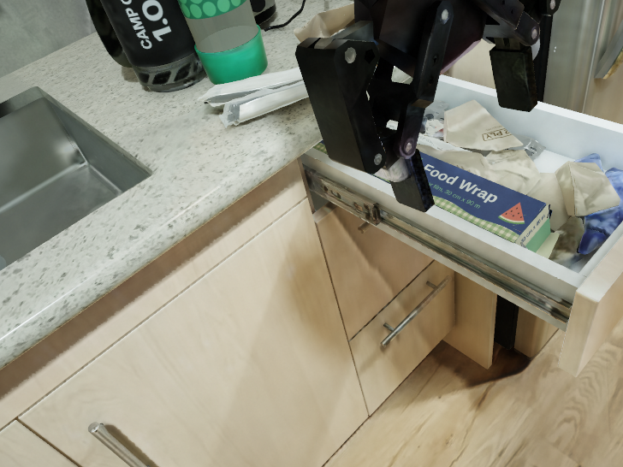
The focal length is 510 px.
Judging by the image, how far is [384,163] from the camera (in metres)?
0.23

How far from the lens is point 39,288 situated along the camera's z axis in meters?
0.47

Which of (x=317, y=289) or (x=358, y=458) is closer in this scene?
(x=317, y=289)

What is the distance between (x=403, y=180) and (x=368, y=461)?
1.04 metres

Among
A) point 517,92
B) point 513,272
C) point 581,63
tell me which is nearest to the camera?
point 517,92

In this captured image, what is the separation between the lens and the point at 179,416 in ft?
2.24

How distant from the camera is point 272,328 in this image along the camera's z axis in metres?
0.74

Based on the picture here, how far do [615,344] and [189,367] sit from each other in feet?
3.45

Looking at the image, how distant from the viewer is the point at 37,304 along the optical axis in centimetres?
45.7

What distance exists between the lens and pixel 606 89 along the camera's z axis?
75.9 cm

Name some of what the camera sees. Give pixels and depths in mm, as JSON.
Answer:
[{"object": "drawer", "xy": [420, 305], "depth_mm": 974}, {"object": "brown napkin", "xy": [476, 134], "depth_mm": 679}, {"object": "white wrapped utensils", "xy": [286, 79], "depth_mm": 603}, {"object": "cabinet door", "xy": [276, 377], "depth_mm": 801}]

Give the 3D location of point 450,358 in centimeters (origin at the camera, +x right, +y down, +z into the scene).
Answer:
(34.9, 31.4, 127.6)

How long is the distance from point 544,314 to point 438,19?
37.7 cm

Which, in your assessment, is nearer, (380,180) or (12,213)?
(380,180)

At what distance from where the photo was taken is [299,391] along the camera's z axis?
2.835 ft

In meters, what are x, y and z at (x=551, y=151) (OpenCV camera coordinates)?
(0.313, -0.107, 0.661)

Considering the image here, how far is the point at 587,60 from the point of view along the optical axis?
67.1cm

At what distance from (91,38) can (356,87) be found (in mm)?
886
